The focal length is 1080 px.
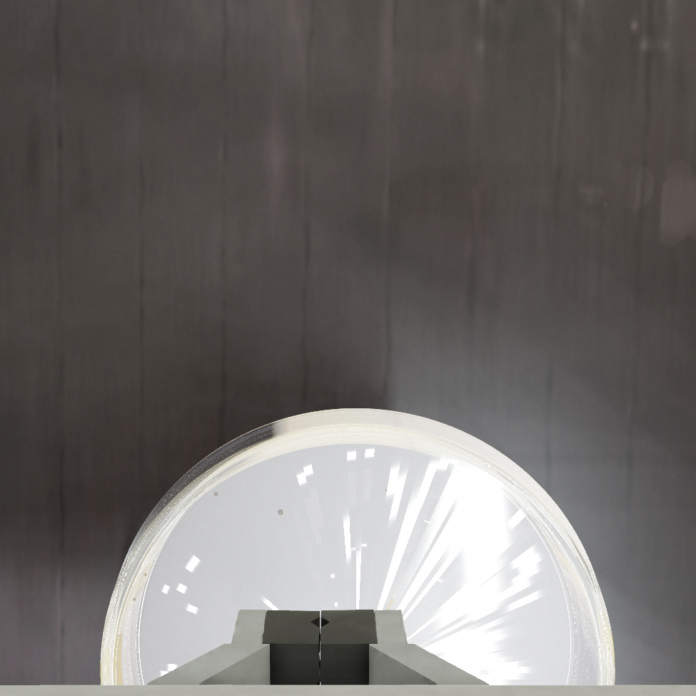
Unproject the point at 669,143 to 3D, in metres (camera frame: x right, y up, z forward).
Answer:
(0.061, 0.039, 0.205)

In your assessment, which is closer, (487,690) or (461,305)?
(487,690)

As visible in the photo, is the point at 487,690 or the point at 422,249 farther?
the point at 422,249

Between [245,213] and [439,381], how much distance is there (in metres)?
0.050

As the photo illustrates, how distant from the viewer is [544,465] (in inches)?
8.37

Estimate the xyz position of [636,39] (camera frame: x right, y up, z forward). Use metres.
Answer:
(0.054, 0.058, 0.203)

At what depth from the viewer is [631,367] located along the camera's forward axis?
0.690ft

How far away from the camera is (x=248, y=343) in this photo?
0.210 meters

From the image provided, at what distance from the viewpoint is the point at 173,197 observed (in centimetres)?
20.7

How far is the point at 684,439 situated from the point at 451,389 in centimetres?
4.7

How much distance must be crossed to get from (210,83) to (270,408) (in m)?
0.063

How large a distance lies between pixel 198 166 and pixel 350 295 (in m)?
0.038

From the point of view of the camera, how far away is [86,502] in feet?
0.702

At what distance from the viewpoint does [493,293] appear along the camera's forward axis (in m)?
0.209

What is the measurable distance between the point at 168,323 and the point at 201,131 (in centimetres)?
3.7

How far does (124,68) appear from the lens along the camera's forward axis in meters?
0.204

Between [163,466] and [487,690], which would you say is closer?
[487,690]

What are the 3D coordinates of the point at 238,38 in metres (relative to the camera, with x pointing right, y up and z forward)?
(-0.021, 0.058, 0.204)

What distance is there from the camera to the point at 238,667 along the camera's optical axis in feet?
0.558

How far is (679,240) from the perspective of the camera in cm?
20.7

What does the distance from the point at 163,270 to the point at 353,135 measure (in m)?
0.045
